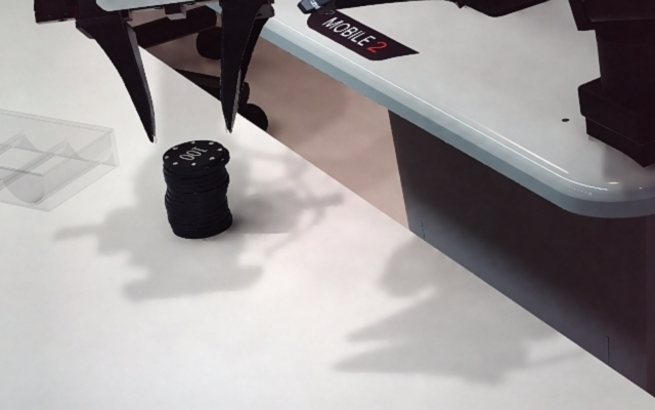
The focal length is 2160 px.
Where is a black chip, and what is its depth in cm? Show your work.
Pixel: (187, 154)
Endpoints: (162, 155), (224, 155)
Span in pixels = 224 - 162 = 62 px
Actual span ≈ 3.9 cm
Distance from the camera = focal length * actual span / span in pixels = 2160 * 3.9 / 62 = 135.9 cm
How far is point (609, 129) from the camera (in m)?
1.374
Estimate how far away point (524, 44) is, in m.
1.553
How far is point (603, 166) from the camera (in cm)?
136.0
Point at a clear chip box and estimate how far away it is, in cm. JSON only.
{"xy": [40, 148], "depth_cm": 148.5}
